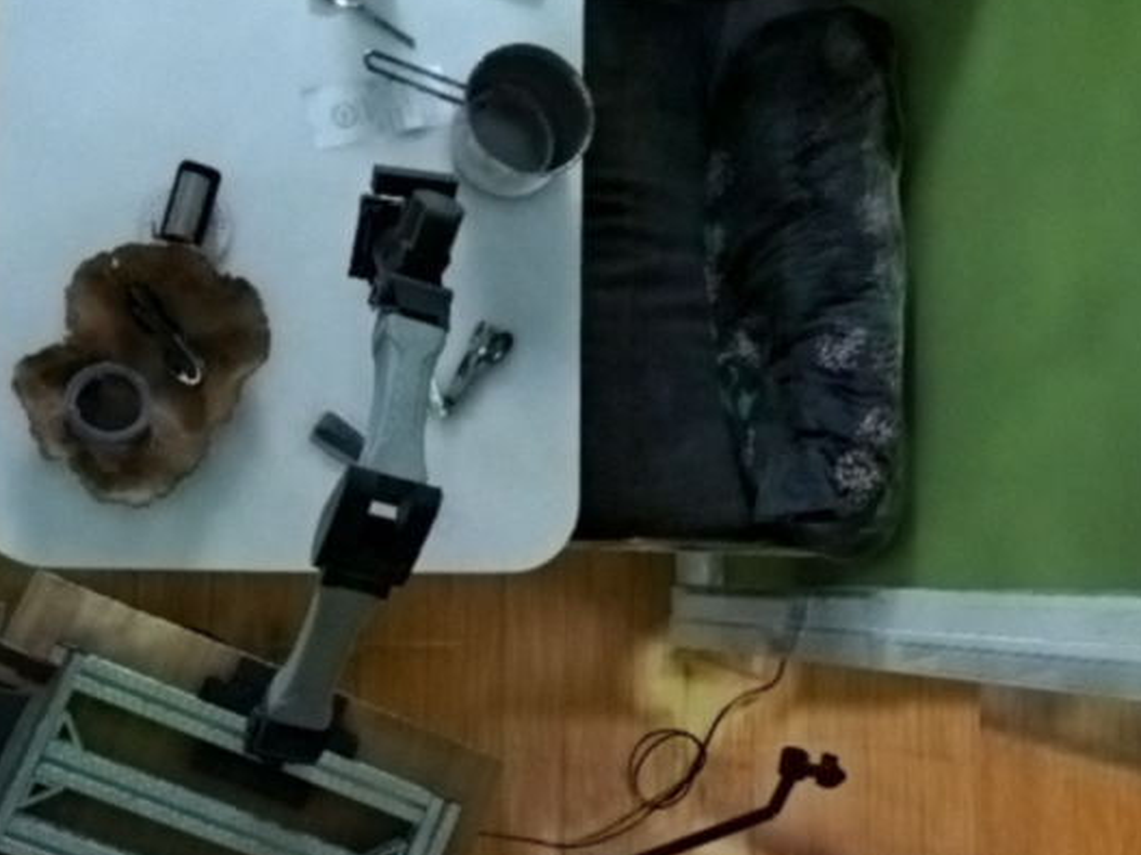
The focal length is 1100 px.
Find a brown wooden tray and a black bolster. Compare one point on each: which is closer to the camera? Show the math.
Brown wooden tray: at (185, 436), depth ≈ 129.6 cm
Black bolster: at (825, 472), depth ≈ 158.0 cm
Depths: 129.6 < 158.0
Answer: brown wooden tray
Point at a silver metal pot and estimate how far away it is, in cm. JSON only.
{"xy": [535, 128], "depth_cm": 149.1}
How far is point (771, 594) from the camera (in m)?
1.95
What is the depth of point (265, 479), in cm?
135.1
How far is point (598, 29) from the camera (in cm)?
177.5
